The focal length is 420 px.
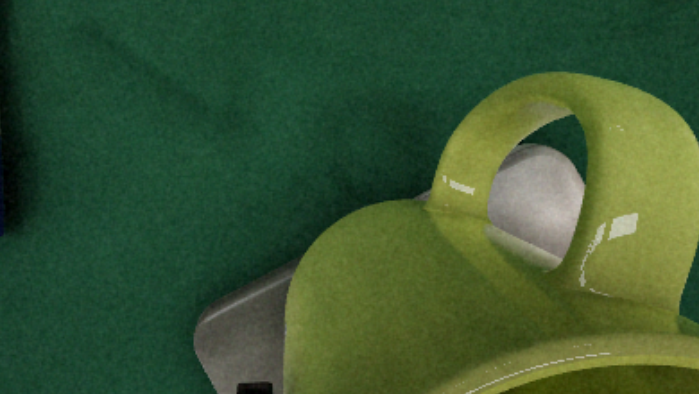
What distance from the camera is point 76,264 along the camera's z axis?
147mm

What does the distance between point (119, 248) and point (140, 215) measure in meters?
0.01

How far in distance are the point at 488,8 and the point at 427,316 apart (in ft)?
0.41

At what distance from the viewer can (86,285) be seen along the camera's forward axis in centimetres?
14.9

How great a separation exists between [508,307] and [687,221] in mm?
29

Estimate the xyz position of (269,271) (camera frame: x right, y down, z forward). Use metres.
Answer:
(-0.032, 0.027, 0.159)

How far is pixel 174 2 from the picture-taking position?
0.13m

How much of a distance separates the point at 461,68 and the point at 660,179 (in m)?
0.10

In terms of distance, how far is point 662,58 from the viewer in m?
0.17

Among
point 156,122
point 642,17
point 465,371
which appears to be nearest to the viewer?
point 465,371

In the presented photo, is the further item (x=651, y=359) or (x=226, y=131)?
(x=226, y=131)

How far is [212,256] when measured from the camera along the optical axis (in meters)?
0.15

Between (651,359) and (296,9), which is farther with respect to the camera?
(296,9)

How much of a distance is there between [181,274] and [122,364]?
0.04 metres

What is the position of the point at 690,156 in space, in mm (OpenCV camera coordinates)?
(49, -7, 73)

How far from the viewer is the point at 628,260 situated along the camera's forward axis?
7.1cm

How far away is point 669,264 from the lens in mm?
72

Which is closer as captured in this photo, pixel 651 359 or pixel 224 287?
pixel 651 359

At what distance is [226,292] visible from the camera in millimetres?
158

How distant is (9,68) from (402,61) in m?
0.14

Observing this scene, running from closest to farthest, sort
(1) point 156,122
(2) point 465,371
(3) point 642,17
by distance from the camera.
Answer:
(2) point 465,371 → (1) point 156,122 → (3) point 642,17

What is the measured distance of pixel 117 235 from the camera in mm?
147

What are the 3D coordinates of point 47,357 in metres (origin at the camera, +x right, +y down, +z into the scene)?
(-0.117, 0.062, 0.151)
